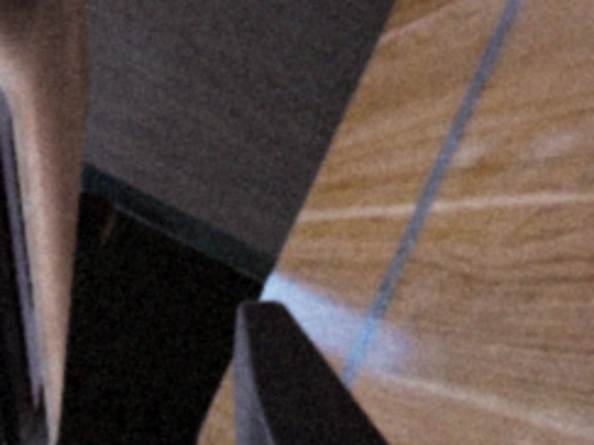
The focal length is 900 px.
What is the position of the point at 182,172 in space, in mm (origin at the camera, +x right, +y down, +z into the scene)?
(-267, -115, 2046)

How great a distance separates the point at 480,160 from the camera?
1.802ft

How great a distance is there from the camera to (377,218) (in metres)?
0.64

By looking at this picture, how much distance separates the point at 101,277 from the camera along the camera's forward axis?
1.91 m

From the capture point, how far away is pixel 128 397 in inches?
75.74

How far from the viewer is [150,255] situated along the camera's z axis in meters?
1.96

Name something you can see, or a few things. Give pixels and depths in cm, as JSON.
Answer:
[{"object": "black keycard holder", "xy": [23, 3], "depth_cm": 8.6}]

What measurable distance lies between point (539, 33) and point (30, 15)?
0.51 metres

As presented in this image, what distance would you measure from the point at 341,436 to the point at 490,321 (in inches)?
15.95

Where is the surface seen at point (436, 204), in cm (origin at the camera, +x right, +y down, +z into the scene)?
(8.3, -1.1, 57.2)

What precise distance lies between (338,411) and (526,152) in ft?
1.50

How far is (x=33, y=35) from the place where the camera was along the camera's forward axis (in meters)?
0.09

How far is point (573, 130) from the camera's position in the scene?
479 millimetres

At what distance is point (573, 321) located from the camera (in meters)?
0.41
